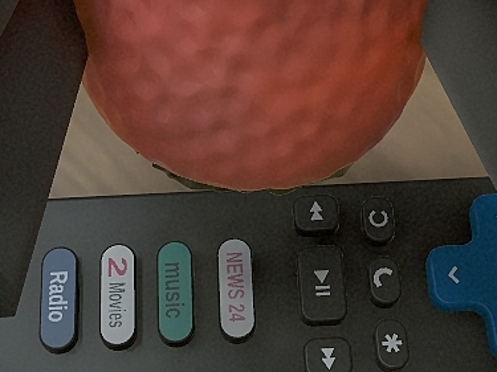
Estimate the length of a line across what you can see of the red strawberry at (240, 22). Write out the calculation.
Real span ≈ 3.6 cm
Endpoints: (79, 22), (421, 22)
Span in pixels = 421 − 79 = 342 px
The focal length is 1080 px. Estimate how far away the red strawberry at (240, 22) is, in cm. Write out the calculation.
Distance from the camera = focal length × real span / span in pixels = 1080 × 3.6 / 342 = 11.4 cm
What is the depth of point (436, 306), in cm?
18.1
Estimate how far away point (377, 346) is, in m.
0.17
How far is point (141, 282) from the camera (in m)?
0.18
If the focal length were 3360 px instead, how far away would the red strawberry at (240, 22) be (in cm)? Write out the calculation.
Distance from the camera = focal length × real span / span in pixels = 3360 × 3.6 / 342 = 35.4 cm
